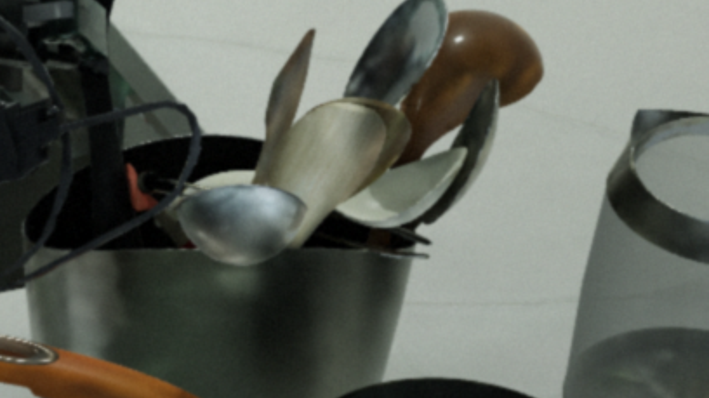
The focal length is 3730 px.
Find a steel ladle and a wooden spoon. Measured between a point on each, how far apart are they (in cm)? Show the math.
Steel ladle: at (258, 233), depth ≈ 187.8 cm
Wooden spoon: at (329, 150), depth ≈ 191.7 cm
Difference across the image ≈ 5.5 cm
Depth difference = 191.7 - 187.8 = 3.9 cm
Total distance = sqrt(difference across the image^2 + depth difference^2) = sqrt(5.5^2 + 3.9^2) = 6.7 cm
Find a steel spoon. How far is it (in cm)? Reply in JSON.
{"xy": [416, 40], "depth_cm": 204.6}
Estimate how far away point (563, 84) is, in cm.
246.0
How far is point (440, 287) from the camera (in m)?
2.244
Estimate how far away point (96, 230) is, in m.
2.049
